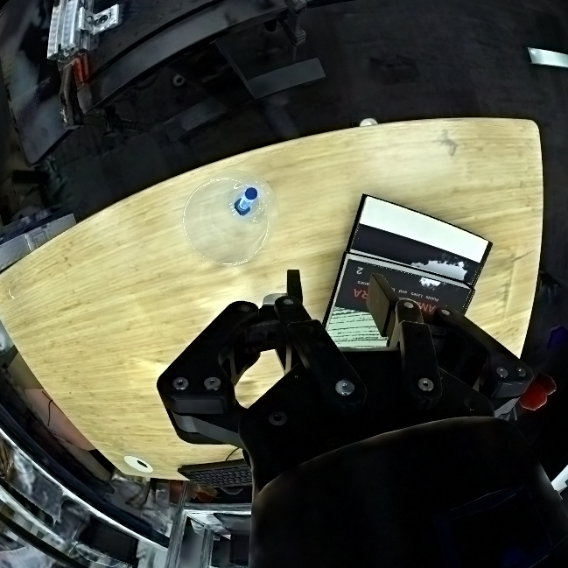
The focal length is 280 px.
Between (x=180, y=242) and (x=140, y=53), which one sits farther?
(x=180, y=242)

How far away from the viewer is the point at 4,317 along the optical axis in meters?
0.459

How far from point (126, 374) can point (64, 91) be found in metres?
0.506

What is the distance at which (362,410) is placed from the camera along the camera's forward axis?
0.073 meters

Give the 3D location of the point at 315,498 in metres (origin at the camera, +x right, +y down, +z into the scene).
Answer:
(0.005, 0.034, 0.036)

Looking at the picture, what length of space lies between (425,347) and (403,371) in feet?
0.047

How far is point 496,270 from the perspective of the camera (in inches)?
14.94

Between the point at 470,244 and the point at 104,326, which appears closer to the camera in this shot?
the point at 470,244

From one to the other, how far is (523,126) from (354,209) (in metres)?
0.326

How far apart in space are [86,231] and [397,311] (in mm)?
459

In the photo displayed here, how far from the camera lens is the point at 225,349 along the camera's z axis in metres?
0.097

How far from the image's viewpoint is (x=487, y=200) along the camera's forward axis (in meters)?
0.334

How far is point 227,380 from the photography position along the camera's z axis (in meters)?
0.080

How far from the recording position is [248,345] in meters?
0.122

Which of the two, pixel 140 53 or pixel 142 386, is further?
pixel 142 386

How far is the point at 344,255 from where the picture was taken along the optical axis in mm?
352

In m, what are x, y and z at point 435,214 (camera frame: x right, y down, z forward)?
(0.212, -0.099, 0.350)
